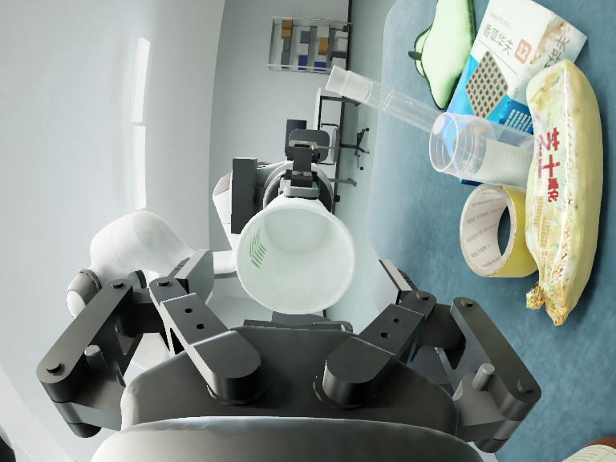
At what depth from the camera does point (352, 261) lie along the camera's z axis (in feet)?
0.520

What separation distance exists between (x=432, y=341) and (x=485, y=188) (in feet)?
0.651

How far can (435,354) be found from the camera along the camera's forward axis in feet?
1.702

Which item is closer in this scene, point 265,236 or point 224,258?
point 265,236

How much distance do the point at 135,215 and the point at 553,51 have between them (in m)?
0.617

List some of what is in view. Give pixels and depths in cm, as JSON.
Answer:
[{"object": "clear tube", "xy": [418, 115], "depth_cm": 19.3}, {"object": "yellow snack package", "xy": [567, 169], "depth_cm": 13.4}, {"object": "white paper cup", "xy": [292, 254], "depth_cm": 23.8}]

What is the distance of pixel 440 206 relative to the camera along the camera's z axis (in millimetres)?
423

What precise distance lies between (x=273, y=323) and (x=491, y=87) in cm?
28.8

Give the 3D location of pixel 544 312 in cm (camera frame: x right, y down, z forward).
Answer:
(21.8, 7.5, 19.2)

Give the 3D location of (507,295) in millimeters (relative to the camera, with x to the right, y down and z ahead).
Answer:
(215, 70, 250)

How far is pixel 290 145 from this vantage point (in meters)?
0.220

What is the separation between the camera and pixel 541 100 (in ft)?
0.492

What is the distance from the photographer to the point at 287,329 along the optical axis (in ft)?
0.272

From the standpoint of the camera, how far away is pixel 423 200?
0.488 meters

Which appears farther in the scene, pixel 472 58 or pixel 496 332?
pixel 472 58

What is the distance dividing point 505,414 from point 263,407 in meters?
0.063

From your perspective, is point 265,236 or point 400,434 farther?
point 265,236

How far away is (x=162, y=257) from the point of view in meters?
0.449
